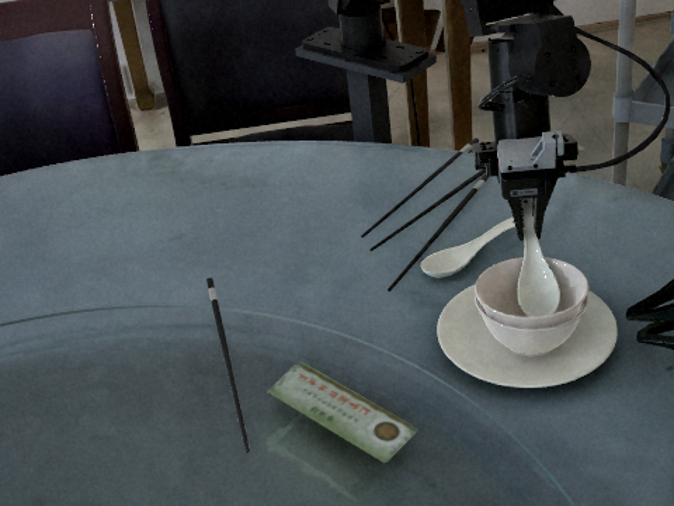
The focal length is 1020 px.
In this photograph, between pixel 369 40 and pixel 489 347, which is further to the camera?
pixel 369 40

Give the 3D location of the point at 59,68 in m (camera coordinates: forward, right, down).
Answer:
(1.750, -0.477, -0.317)

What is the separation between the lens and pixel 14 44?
1.751 meters

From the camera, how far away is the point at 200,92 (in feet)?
6.929

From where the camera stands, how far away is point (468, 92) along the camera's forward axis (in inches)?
103.90

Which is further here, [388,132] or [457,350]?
[388,132]

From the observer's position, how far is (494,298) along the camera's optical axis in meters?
1.052

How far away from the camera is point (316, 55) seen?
154.4cm

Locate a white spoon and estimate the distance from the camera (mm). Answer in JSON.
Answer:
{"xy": [444, 267], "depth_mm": 1180}

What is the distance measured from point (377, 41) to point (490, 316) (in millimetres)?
624

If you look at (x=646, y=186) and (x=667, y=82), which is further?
(x=646, y=186)

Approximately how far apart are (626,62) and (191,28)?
2.828 ft

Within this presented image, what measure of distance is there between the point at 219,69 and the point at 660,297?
1.301 m

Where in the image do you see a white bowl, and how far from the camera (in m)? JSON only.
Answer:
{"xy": [535, 343], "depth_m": 0.993}

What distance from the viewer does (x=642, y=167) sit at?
2.750 metres

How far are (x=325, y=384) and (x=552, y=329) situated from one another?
225 millimetres

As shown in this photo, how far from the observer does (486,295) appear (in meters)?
1.041

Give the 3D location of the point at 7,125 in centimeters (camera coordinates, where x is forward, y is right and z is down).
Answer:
(178.5, -57.7, -22.3)

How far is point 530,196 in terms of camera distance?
96.3cm
